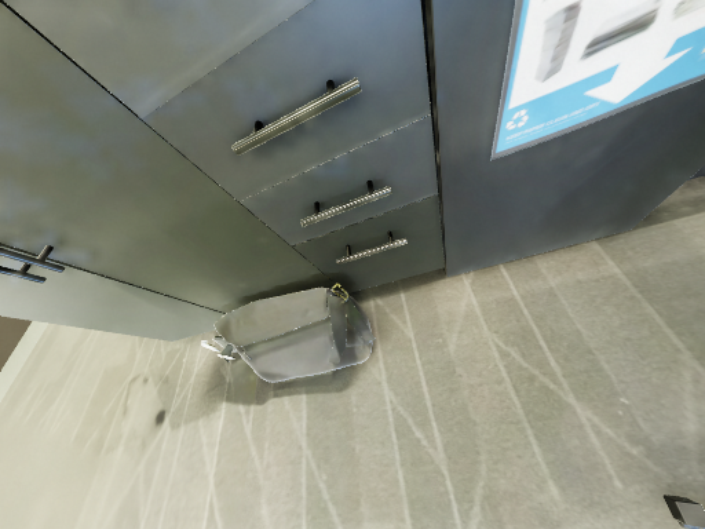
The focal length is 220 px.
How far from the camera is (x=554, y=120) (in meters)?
0.29

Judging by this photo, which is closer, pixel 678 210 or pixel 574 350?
pixel 574 350

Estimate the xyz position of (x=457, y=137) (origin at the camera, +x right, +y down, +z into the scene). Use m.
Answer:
(0.143, -0.173, 0.303)

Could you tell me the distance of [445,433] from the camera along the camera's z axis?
0.55 metres

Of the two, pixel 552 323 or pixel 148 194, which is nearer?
pixel 148 194

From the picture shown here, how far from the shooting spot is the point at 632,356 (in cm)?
48.7

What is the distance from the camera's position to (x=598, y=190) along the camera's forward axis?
1.405 ft

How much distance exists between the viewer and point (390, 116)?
27.3 cm

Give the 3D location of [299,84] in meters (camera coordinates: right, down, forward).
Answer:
(-0.056, -0.190, 0.236)

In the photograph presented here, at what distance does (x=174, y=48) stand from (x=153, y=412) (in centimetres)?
127.6

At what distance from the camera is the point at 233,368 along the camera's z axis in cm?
87.5

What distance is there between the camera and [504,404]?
0.53 m

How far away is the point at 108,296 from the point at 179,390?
0.59 metres

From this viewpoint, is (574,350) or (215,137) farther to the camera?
(574,350)

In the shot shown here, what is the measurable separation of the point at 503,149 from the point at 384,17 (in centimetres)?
23.4

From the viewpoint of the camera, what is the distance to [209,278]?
0.55 metres

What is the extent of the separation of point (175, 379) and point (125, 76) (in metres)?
1.15

